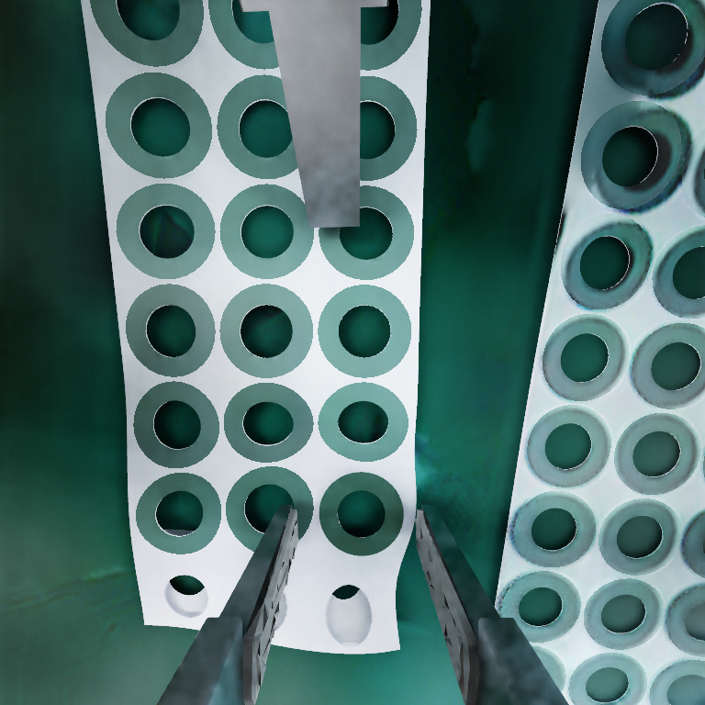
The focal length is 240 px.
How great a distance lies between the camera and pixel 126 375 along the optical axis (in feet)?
0.28

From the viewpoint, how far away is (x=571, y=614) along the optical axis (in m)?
0.10

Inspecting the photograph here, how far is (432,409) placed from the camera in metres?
0.09

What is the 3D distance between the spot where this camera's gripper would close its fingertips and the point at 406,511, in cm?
2.0

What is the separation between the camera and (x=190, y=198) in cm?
8.2

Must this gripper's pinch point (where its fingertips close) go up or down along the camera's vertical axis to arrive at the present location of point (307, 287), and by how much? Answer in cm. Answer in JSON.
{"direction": "up", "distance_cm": 8.6}

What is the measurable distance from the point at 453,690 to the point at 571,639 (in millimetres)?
54

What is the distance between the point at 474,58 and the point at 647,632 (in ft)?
0.74

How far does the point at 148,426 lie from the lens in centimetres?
8.7

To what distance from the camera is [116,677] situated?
0.10 m

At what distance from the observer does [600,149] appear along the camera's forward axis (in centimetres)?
7.9

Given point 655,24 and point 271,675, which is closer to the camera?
point 655,24

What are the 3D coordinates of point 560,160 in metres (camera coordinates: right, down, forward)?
(0.072, -0.066, 0.083)

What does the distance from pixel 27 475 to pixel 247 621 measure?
11.4 cm

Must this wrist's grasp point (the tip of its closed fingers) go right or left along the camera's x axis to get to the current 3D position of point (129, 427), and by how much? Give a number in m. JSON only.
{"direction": "left", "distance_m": 0.083}

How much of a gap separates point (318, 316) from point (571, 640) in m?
0.17

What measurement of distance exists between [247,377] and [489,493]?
0.10 m

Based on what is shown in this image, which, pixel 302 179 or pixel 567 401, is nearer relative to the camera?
pixel 302 179

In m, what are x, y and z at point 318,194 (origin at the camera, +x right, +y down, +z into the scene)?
(-0.009, -0.045, 0.068)

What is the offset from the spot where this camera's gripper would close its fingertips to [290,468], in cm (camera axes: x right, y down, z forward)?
(-2.5, -2.0, 0.3)

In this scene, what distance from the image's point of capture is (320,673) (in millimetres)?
102

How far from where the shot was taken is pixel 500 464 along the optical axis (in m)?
0.09

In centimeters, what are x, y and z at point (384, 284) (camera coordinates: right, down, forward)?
(1.1, -2.4, 8.3)

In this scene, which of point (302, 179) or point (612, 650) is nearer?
point (302, 179)
